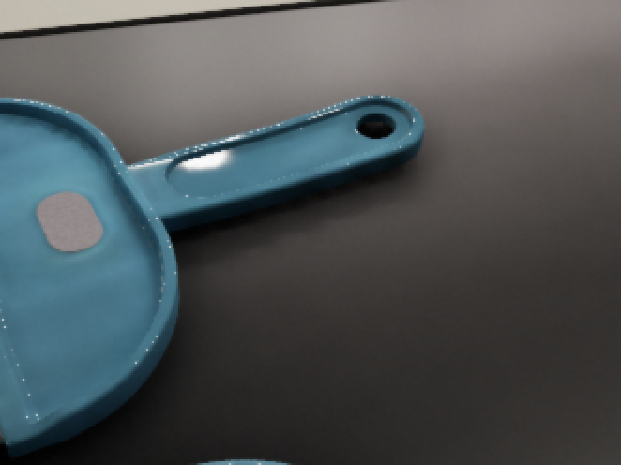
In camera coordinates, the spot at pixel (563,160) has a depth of 28.2 centimetres.
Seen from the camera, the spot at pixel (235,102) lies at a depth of 29.4 centimetres.
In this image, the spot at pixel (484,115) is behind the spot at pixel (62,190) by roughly 4.1 centimetres.
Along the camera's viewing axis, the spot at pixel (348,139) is 27.3 centimetres out.
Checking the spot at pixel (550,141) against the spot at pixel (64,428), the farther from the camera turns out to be the spot at pixel (550,141).
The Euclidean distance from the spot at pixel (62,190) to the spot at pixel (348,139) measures 8.2 centimetres.
